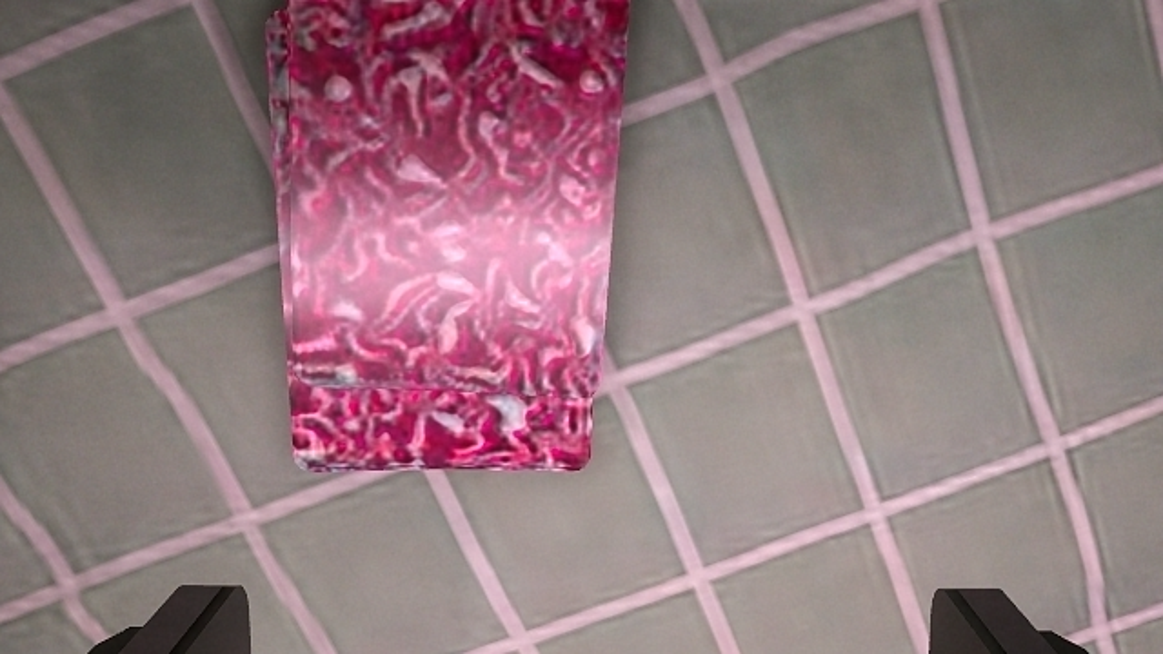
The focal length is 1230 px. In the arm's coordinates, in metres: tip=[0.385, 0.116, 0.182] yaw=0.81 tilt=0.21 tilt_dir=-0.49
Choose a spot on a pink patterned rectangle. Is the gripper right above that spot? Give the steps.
Pink patterned rectangle: pixel (553, 438)
Going straight down, the gripper lands at: (564, 373)
Gap right in the picture ≈ -0.002 m
Gap up in the picture ≈ -0.015 m
Picture right, in the arm's axes = (cos(yaw), sin(yaw)) = (cos(0.81), sin(0.81)) = (0.689, 0.724)
Picture up, in the arm's axes = (-sin(yaw), cos(yaw)) = (-0.724, 0.689)
Move = gap right × picture right + gap up × picture up = -0.002 × (0.689, 0.724) + (-0.015) × (-0.724, 0.689) = (0.009, -0.012) m
Target = tip + move = (0.385, 0.116) + (0.009, -0.012) = (0.394, 0.104) m
Distance to move = √(0.009² + (-0.012)²) = 0.015 m
Lined up (within 0.02 m)? 0.015 < 0.02, so yes
